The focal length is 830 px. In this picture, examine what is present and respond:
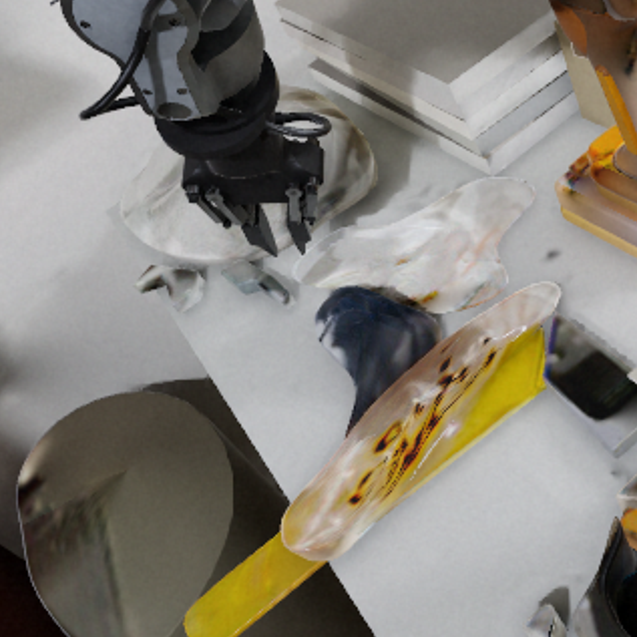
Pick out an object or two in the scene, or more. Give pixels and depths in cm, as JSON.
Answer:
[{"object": "crumpled white sheet", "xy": [463, 238], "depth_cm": 60.8}]

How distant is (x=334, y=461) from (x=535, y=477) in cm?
12.5

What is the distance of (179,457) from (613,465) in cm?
61.0

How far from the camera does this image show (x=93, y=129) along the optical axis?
100.8cm

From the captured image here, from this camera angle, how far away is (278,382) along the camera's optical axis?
0.607 m

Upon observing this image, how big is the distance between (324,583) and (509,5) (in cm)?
70.7

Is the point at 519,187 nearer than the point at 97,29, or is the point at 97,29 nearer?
the point at 97,29

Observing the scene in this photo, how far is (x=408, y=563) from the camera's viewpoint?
1.500ft

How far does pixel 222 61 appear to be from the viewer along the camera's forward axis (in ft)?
1.451

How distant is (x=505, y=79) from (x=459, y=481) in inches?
12.50

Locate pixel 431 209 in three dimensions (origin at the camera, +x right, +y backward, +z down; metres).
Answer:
(0.091, -0.651, -0.086)

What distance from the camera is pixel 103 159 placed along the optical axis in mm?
1029

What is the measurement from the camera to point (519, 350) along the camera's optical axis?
1.679ft

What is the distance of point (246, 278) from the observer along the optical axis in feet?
2.252

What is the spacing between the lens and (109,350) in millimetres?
1153

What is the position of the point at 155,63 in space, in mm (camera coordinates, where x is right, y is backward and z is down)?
(-73, -406, -119)
